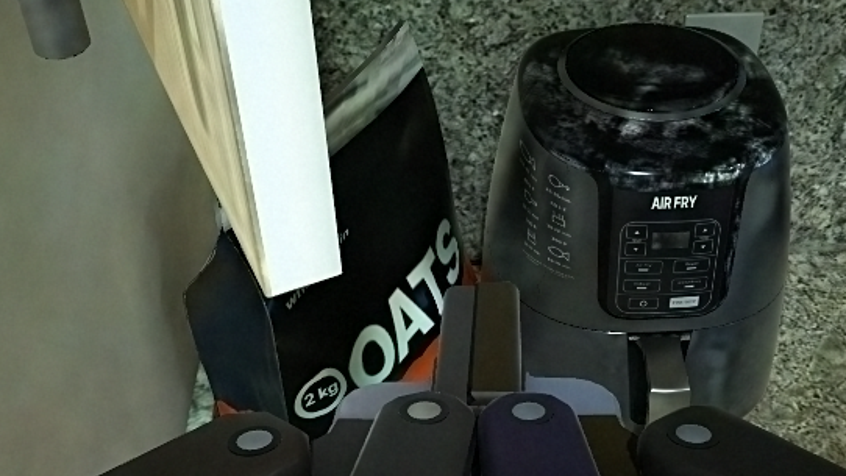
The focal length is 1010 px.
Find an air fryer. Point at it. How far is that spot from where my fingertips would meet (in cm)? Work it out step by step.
Where the fingertips would meet: pixel (479, 338), depth ≈ 16.4 cm
Air fryer: pixel (665, 230), depth ≈ 74.2 cm
Ahead = object depth − fingertip depth = 74.2 − 16.4 = 57.8 cm
Right of the fingertips ≈ 13.0 cm
Down from the fingertips ≈ 1.1 cm
Straight-line distance = √(ahead² + right² + down²) = √(57.8² + 13.0² + 1.1²) = 59.3 cm
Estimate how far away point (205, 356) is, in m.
0.782
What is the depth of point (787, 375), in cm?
98.4
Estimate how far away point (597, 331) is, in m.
0.797
